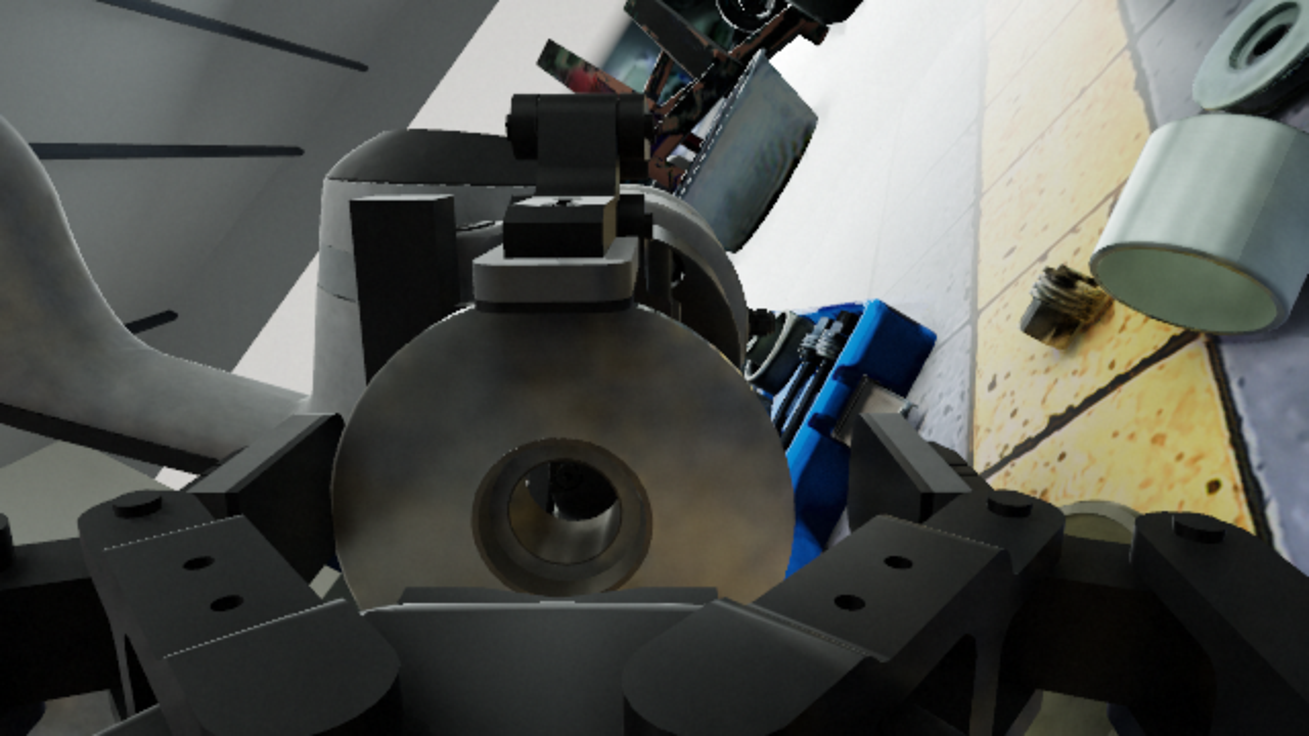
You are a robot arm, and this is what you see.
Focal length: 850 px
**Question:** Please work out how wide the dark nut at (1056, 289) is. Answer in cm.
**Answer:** 3.3 centimetres

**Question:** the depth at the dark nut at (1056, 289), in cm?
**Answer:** 44.6 centimetres

